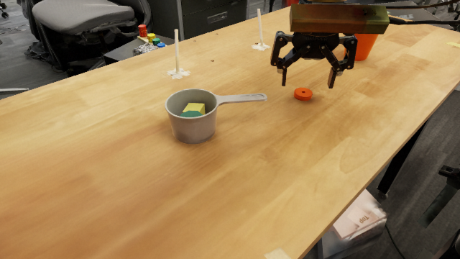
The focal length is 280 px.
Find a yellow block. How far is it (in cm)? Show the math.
Pixel: (200, 106)
Endpoints: (185, 107), (204, 109)
Apparent size = √((204 - 185)² + (109 - 107)²) = 19 px
Physical size ≈ 3.3 cm
Depth = focal length × physical size / apparent size = 280 × 3.3 / 19 = 48.6 cm
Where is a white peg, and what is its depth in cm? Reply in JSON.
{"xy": [176, 73], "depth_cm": 65.1}
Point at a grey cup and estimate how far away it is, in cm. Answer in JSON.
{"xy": [205, 124], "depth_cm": 44.7}
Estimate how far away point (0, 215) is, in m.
0.366
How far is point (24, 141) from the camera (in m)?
0.476
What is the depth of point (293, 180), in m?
0.413
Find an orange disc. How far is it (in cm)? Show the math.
Pixel: (299, 94)
Endpoints: (294, 94), (312, 94)
Apparent size = 312 - 294 = 18 px
Physical size ≈ 3.7 cm
Depth = focal length × physical size / apparent size = 280 × 3.7 / 18 = 57.6 cm
